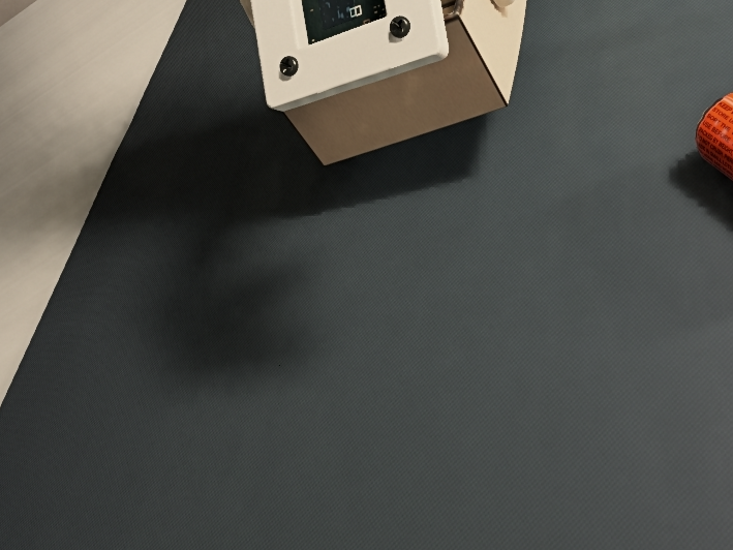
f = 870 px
- point [594, 531] distance to camera: 19.5 centimeters
- point [391, 151] camera distance: 29.9 centimeters
- point [666, 340] depth value: 21.2 centimeters
- distant one of point [62, 508], point [449, 476]: point [62, 508]
- relative depth point [94, 90] wrt point [521, 61]: 14.4 centimeters
- point [62, 508] ↔ point [666, 340] distance: 19.4 centimeters
